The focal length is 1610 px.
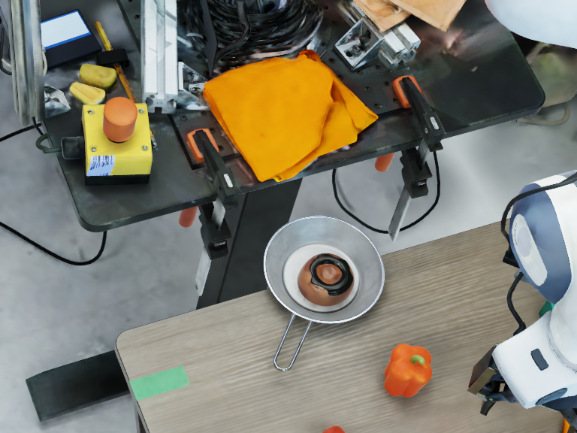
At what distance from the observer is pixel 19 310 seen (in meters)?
2.503

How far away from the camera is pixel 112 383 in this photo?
7.927 feet

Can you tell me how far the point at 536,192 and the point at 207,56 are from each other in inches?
22.32

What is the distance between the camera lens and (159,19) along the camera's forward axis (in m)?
1.896

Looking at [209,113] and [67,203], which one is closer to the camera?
[209,113]

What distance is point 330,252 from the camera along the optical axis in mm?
1825

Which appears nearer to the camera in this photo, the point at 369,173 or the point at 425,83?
the point at 425,83

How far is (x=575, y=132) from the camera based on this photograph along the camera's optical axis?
2.826 metres

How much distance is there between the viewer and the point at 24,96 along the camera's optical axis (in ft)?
5.874

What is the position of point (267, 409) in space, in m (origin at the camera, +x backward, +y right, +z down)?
(-1.717, -0.023, 0.205)

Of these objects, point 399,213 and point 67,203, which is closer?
point 399,213

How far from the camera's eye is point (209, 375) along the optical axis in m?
1.725

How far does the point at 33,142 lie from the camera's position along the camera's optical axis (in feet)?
8.706

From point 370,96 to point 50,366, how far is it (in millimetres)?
802

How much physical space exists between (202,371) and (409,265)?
0.277 metres

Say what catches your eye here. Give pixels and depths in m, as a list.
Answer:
- clamp [218,171]: 1.798 m
- bell pepper [406,360]: 1.709 m
- yellow emergency stop box [110,152]: 1.775 m
- brown toy doughnut [325,287]: 1.766 m
- coiled black cable [240,20]: 1.873 m
- orange cloth [281,143]: 1.859 m

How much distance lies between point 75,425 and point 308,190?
0.564 meters

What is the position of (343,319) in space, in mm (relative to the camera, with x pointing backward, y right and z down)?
(-1759, 60, 112)
